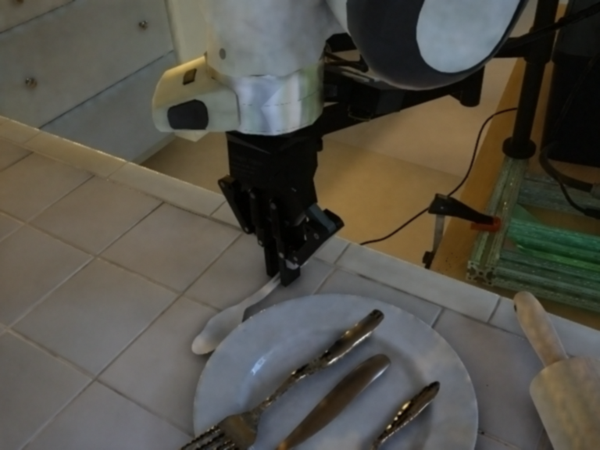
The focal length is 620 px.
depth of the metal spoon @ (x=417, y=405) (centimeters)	46.6
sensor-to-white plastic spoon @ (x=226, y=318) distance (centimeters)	55.4
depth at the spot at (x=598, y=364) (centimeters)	44.2
